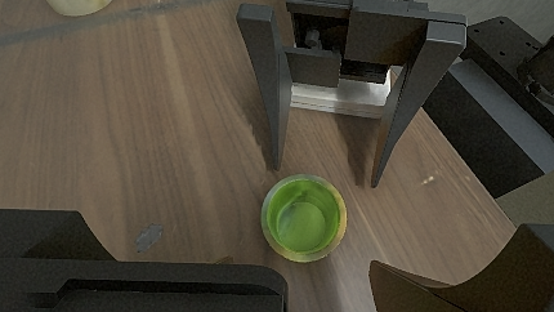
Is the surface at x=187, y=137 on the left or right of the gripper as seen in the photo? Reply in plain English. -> To reach the surface at x=187, y=137, the hand has to go left.
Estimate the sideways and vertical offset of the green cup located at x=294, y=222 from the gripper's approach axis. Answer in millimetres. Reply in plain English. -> The sideways and vertical offset from the gripper's axis to the green cup located at x=294, y=222 is 7 millimetres left and 23 millimetres down.
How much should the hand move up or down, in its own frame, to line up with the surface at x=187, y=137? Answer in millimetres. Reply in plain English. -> The up/down offset of the surface at x=187, y=137 from the tool axis, in gripper coordinates, is 19 millimetres up.
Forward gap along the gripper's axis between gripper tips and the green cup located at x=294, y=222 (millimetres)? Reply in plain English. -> Measured along the approach axis, the fingertips are short of the green cup located at x=294, y=222 by 57 millimetres.
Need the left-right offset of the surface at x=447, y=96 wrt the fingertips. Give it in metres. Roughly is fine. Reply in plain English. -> The lateral offset of the surface at x=447, y=96 from the gripper fingertips is 0.17 metres right.
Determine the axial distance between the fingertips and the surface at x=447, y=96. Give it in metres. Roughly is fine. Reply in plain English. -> For the fingertips to be even with the surface at x=447, y=96, the arm must advance 0.21 metres.
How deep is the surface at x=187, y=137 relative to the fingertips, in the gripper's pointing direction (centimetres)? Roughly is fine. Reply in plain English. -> The gripper's remaining advance to be level with the surface at x=187, y=137 is 12 centimetres.
